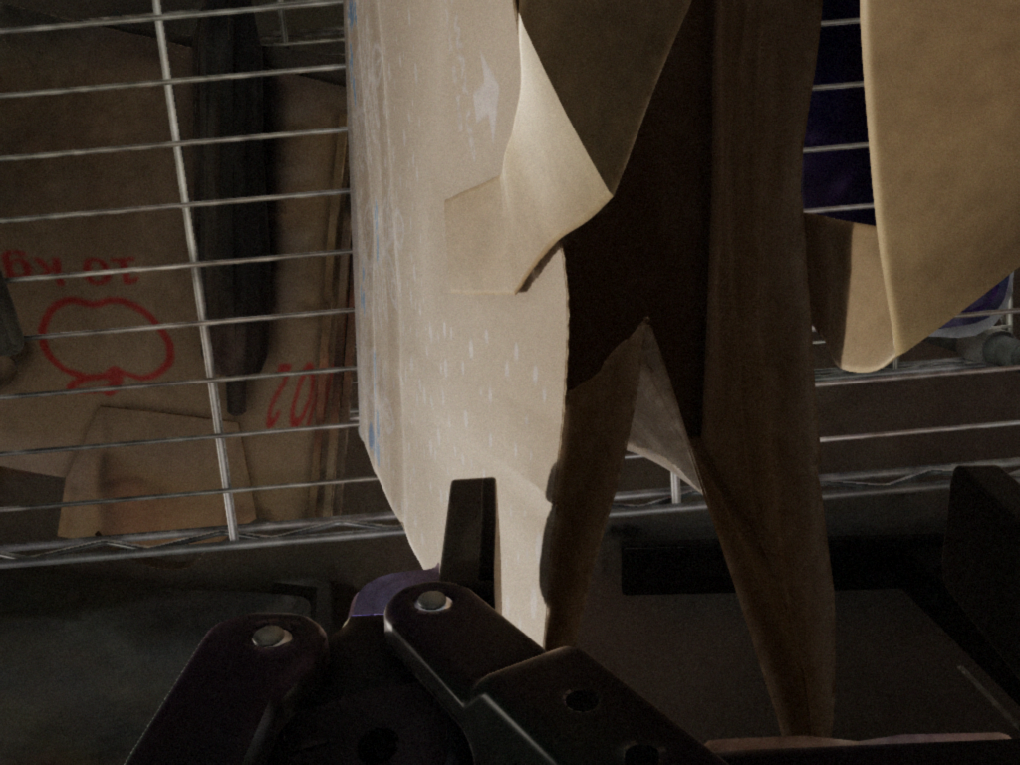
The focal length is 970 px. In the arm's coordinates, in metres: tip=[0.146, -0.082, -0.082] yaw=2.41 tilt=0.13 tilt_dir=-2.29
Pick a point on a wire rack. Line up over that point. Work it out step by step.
Wire rack: pixel (164, 55)
Going straight down, the gripper lands at: (703, 495)
Gap right in the image ≈ -0.203 m
Gap up in the image ≈ 0.131 m
Image right, in the arm's axes = (cos(yaw), sin(yaw)) = (cos(2.41), sin(2.41)) = (-0.744, 0.668)
Image up, in the arm's axes = (-sin(yaw), cos(yaw)) = (-0.668, -0.744)
Move = gap right × image right + gap up × image up = -0.203 × (-0.744, 0.668) + 0.131 × (-0.668, -0.744) = (0.064, -0.233) m
Target = tip + move = (0.146, -0.082) + (0.064, -0.233) = (0.210, -0.315) m
Distance to move = √(0.064² + (-0.233)²) = 0.242 m
Lined up before moving (within 0.02 m)? 0.242 ≥ 0.02, so no
